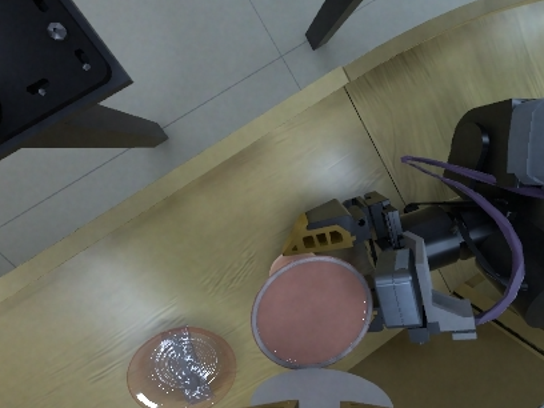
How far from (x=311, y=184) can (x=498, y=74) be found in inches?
8.56

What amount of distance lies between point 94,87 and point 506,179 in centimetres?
29.6

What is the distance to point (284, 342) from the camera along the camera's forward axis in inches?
8.99

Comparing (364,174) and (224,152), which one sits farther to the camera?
(364,174)

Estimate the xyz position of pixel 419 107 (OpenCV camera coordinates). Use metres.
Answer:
(0.144, -0.091, 0.293)

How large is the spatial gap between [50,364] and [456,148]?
0.380m

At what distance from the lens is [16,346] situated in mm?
299

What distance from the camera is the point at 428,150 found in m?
0.300

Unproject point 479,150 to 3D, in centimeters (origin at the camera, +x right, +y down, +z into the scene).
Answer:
(15.4, -4.0, 21.5)

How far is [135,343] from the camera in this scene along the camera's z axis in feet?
1.007

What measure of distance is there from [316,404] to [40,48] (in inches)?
11.41

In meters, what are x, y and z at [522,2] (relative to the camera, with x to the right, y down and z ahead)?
(0.227, -0.182, 0.266)

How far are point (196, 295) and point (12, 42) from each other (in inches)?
8.48

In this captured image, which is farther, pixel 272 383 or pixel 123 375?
pixel 123 375

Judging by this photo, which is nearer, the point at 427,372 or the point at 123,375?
the point at 427,372

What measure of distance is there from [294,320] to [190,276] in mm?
114

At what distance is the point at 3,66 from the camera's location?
259 mm

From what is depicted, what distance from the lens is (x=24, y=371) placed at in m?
0.303

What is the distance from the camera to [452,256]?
0.816 feet

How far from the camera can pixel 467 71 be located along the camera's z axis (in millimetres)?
291

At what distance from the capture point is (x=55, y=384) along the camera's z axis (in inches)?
12.09

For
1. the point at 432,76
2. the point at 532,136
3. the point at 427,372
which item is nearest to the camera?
the point at 532,136

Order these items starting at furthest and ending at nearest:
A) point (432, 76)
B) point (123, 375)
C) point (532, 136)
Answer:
point (123, 375), point (432, 76), point (532, 136)
